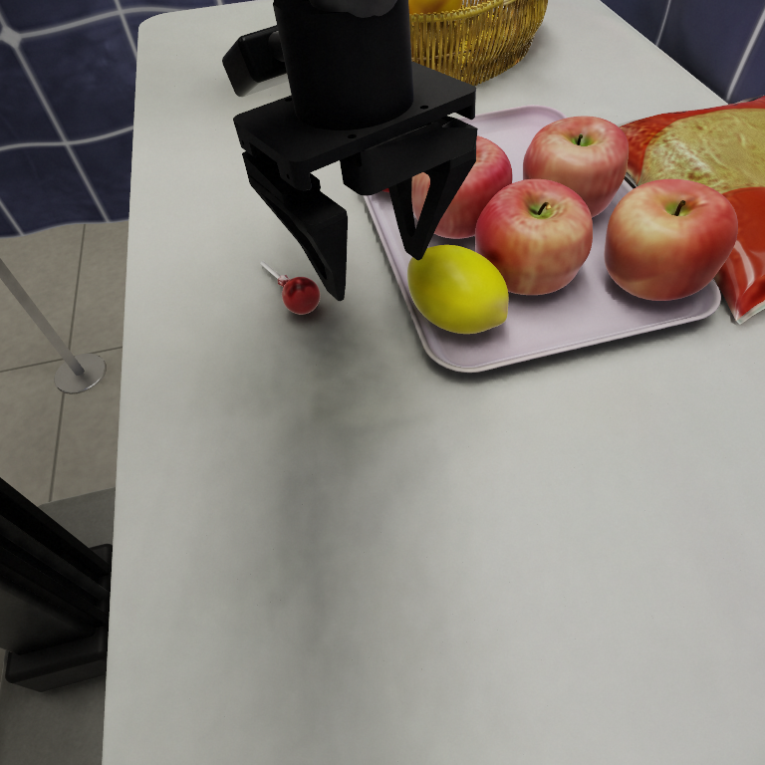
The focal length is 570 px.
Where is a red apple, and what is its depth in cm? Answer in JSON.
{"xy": [664, 264], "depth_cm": 36.5}
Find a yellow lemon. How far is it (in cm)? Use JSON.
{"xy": [474, 300], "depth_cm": 36.1}
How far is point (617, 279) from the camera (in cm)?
40.1
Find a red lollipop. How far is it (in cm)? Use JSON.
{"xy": [301, 301], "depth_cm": 40.3}
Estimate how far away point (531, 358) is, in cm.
37.1
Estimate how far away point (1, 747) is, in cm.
74.2
